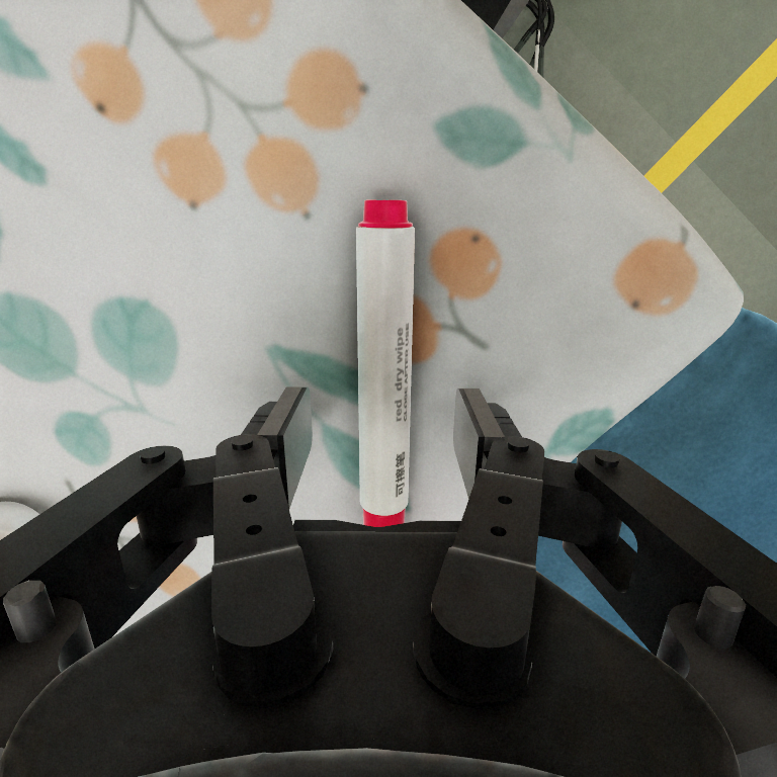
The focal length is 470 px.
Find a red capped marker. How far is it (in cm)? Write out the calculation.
Location: (390, 352)
Opposite edges: (385, 200), (385, 515)
Size in the image = 515 - 200 = 315 px
True size ~ 10.2 cm
Distance from the camera = focal length * true size / size in the image = 470 * 10.2 / 315 = 15.2 cm
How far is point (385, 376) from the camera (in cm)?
14.7
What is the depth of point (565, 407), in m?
0.169
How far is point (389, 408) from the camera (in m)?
0.151
